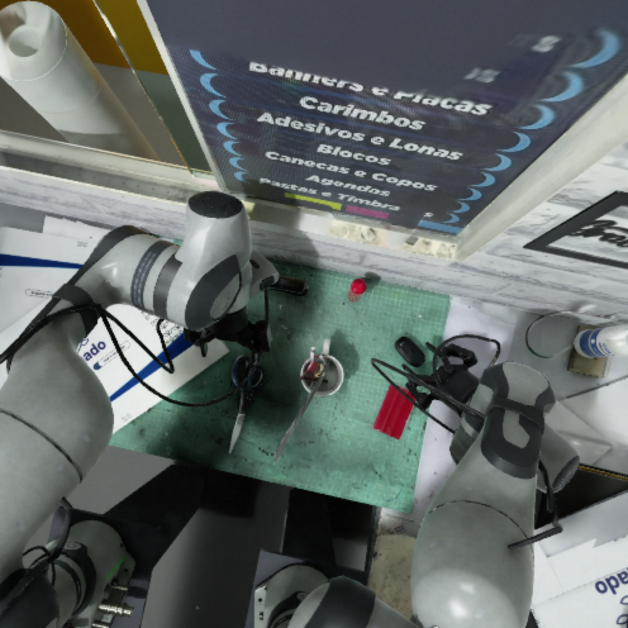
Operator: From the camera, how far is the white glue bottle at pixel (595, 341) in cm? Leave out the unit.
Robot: 95.0
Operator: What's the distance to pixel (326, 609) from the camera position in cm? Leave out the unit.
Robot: 38.7
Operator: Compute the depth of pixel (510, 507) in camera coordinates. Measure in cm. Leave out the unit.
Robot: 47.7
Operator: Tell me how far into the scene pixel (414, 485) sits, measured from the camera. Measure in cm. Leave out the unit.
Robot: 100.0
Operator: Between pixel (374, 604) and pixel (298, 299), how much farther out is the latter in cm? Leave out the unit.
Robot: 63.7
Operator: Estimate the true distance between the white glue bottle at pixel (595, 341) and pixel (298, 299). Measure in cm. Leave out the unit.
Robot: 59.1
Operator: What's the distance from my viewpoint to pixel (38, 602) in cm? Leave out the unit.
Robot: 39.6
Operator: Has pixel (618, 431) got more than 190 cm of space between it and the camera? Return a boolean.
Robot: false
